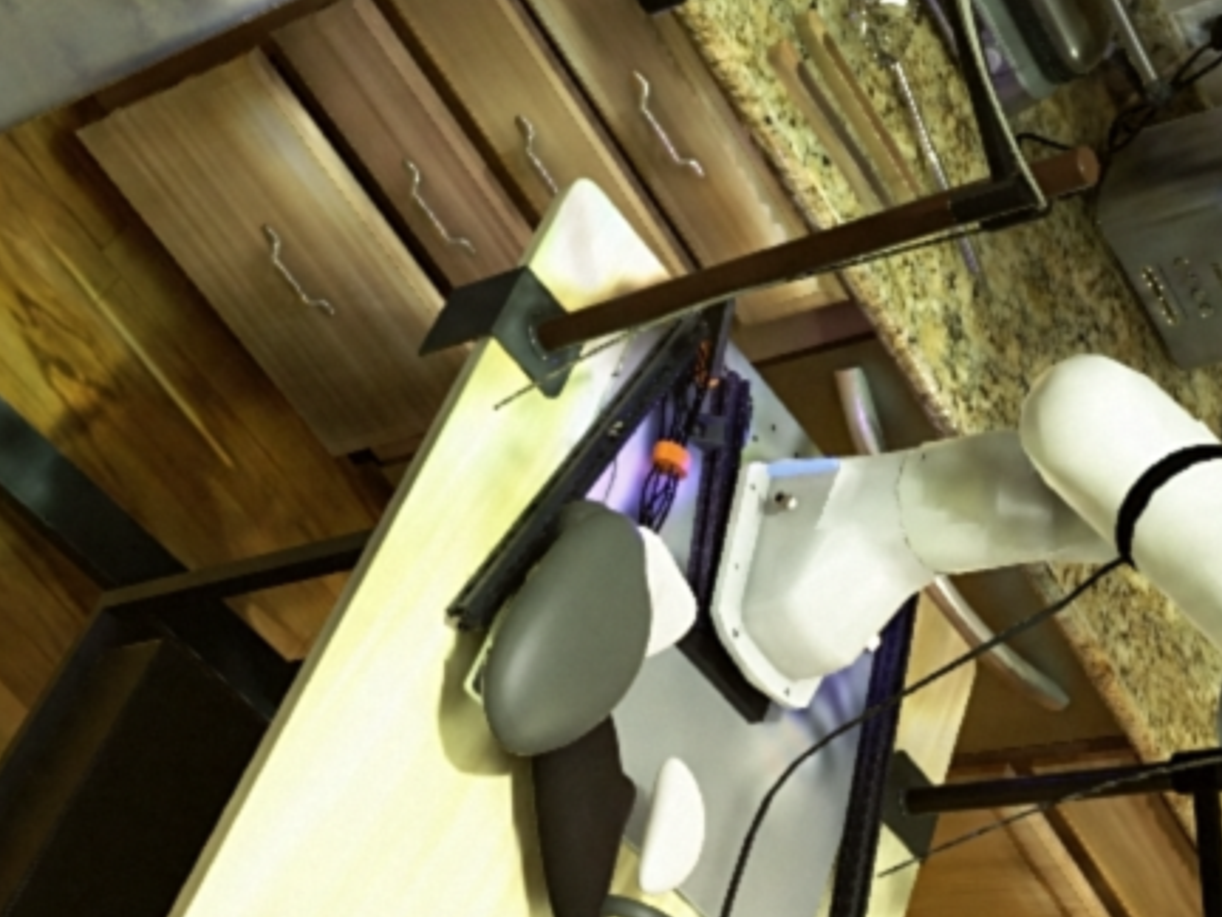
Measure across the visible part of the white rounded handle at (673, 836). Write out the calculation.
Physical size ≈ 9.9 cm
Edge pixels: (661, 894), (687, 770)
Size in pixels = √((687 − 661)² + (894 − 770)²) = 127 px
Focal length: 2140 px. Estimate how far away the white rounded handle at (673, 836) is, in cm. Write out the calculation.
Distance from the camera = focal length × physical size / size in pixels = 2140 × 9.9 / 127 = 166.8 cm
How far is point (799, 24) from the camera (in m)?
2.06
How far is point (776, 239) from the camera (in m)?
2.13
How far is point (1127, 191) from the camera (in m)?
2.44
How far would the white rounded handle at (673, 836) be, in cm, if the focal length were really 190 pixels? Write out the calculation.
Distance from the camera = focal length × physical size / size in pixels = 190 × 9.9 / 127 = 14.8 cm
